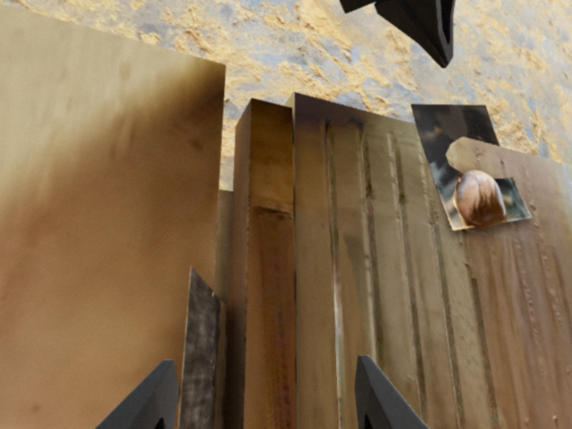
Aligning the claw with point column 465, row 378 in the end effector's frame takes 13 centimeters to the right and 14 centimeters down.
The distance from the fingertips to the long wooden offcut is 13 centimeters.
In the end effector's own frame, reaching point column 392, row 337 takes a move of 8 centimeters to the right, 10 centimeters down and 12 centimeters forward.
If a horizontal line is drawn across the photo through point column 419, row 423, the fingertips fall above it.
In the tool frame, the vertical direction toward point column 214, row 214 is down.
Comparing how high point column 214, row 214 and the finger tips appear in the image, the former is higher.
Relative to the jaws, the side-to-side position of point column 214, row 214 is 4 centimeters to the left.
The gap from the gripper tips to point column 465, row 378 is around 22 centimeters.
